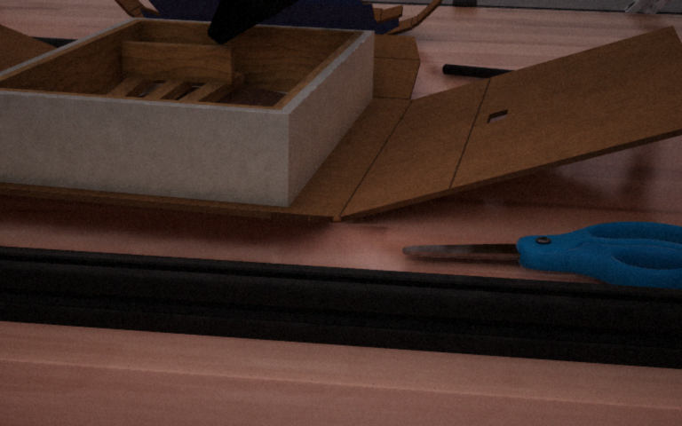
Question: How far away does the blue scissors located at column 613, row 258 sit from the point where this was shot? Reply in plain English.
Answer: As far as I can tell, the blue scissors located at column 613, row 258 are 40.2 centimeters from the camera.

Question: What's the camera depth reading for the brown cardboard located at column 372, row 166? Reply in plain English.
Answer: The brown cardboard located at column 372, row 166 is at a depth of 53.0 centimeters.

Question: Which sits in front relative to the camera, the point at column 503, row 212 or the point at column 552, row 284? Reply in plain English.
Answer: Between the point at column 552, row 284 and the point at column 503, row 212, the nearer to the camera turns out to be the point at column 552, row 284.

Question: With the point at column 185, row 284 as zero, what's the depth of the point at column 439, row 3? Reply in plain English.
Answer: Measured from the camera, the point at column 439, row 3 sits behind the point at column 185, row 284 by 50.3 centimeters.

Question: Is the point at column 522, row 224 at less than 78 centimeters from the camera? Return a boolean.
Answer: True

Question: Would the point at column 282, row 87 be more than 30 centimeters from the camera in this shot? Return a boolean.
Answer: True

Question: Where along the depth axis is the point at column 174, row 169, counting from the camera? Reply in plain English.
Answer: Seen from the camera, the point at column 174, row 169 lies at a depth of 47.6 centimeters.

